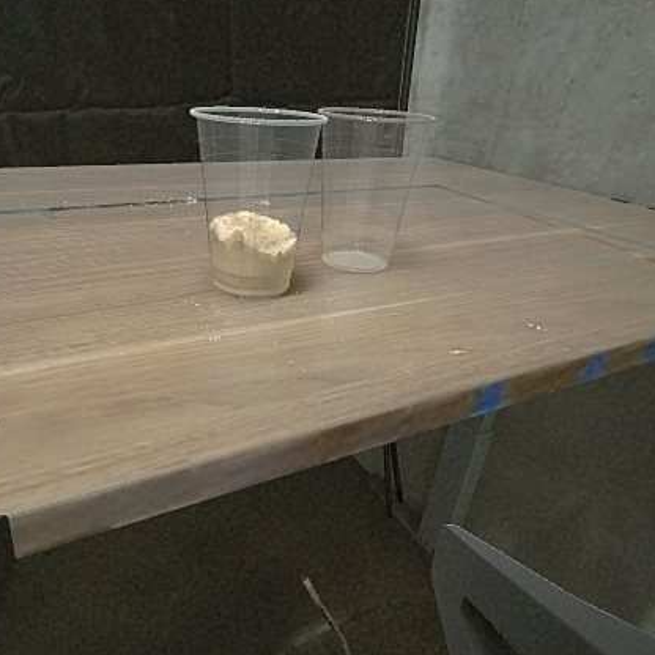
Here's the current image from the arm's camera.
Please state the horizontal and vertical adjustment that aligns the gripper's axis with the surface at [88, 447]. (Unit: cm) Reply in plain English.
The alignment correction needed for the surface at [88, 447] in the tool frame is 6.8 cm left and 5.1 cm down.
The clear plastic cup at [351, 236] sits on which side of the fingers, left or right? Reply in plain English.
I'd say right.
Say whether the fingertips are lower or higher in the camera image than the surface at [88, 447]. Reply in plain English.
The fingertips are lower in the camera image.
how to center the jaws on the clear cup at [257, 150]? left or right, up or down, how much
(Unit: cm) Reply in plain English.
1.1 cm right and 7.0 cm up should do it.
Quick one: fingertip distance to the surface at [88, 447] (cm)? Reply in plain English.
That's about 14.6 cm.
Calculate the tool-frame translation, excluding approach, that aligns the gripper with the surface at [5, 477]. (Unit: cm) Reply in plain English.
To center the surface at [5, 477] on the tool axis, the gripper moves 9.7 cm left and 5.2 cm down.
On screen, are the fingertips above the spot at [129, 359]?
No.
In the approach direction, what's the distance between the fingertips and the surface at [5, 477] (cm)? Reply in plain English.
It's 9.8 cm.
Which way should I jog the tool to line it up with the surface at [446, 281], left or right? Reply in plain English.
The answer is right.
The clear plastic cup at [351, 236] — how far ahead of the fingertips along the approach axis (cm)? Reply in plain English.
36.3 cm in the pointing direction.
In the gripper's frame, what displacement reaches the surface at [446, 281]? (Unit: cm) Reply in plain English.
In the end effector's own frame, reaching the surface at [446, 281] takes a move of 17.7 cm right, 3.7 cm down and 35.9 cm forward.
